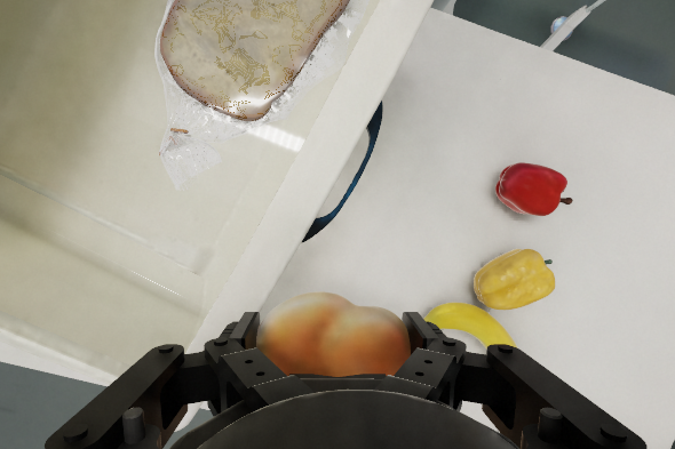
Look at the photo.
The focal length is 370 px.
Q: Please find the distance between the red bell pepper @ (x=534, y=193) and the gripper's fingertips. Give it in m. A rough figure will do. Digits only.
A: 0.40
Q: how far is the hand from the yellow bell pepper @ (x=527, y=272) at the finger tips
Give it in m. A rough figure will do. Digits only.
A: 0.39
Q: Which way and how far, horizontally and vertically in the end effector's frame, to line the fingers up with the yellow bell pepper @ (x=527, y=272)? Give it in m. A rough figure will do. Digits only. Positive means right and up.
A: (0.26, -0.03)
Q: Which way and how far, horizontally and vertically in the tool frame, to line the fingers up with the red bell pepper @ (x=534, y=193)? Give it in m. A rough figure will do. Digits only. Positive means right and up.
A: (0.26, 0.07)
